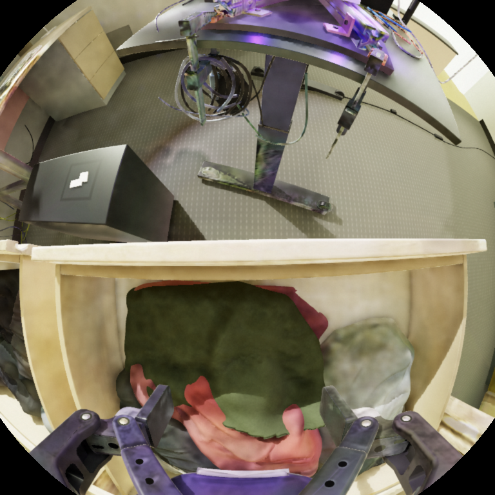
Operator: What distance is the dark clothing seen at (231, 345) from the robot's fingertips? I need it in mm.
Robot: Approx. 91 millimeters.
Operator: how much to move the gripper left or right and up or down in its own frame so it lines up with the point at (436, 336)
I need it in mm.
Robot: 329 millimeters to the right and 48 millimeters down.
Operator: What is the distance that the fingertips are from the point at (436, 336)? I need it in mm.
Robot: Approx. 355 millimeters.
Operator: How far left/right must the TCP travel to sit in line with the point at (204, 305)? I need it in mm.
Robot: 46 millimeters to the left.
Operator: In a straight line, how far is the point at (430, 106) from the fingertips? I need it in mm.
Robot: Approx. 425 millimeters.
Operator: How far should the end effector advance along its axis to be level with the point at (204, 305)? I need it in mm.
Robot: Approx. 105 millimeters.
